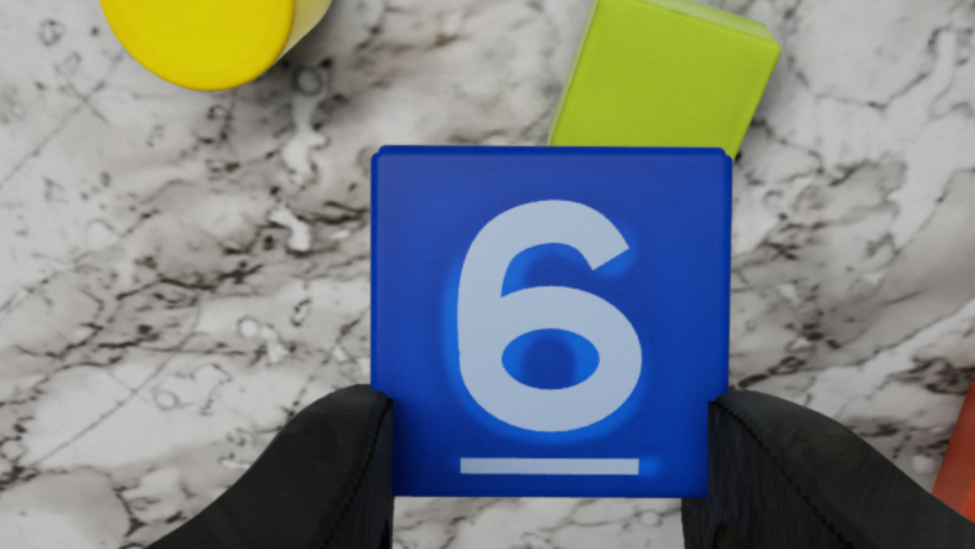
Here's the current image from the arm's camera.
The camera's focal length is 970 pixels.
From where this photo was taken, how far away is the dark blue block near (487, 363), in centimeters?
Along the camera's viewing axis, the dark blue block near (487, 363) is 8cm out.
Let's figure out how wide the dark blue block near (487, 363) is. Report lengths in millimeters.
For the dark blue block near (487, 363), the width is 30mm.
